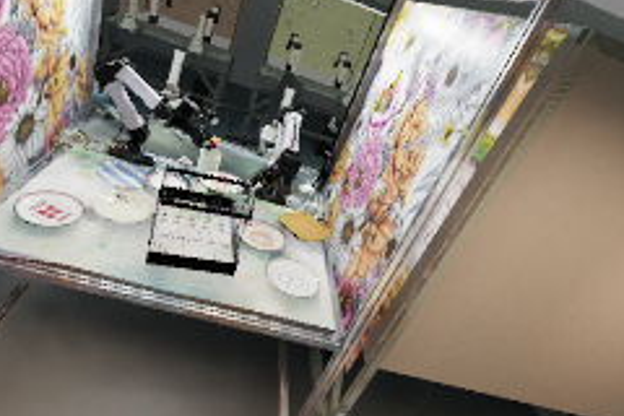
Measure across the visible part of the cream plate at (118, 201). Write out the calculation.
Real span ≈ 20.3 cm
Edges: (91, 206), (152, 206)
Apparent span = 152 - 91 = 61 px
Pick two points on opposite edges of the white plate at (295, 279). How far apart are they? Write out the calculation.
Real span ≈ 19.9 cm
Edges: (267, 265), (319, 291)
Apparent span = sqrt((319 - 267)^2 + (291 - 265)^2) = 58 px
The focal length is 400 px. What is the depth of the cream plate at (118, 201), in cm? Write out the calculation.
Depth = focal length * real span / apparent span = 400 * 20.3 / 61 = 133.1 cm
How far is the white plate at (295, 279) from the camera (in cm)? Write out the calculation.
Depth = focal length * real span / apparent span = 400 * 19.9 / 58 = 137.2 cm
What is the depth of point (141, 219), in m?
1.377
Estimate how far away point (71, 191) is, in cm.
141.3
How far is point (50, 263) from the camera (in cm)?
111.5
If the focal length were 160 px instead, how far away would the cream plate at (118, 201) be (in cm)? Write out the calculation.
Depth = focal length * real span / apparent span = 160 * 20.3 / 61 = 53.2 cm
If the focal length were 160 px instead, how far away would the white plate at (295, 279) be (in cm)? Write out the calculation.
Depth = focal length * real span / apparent span = 160 * 19.9 / 58 = 54.9 cm
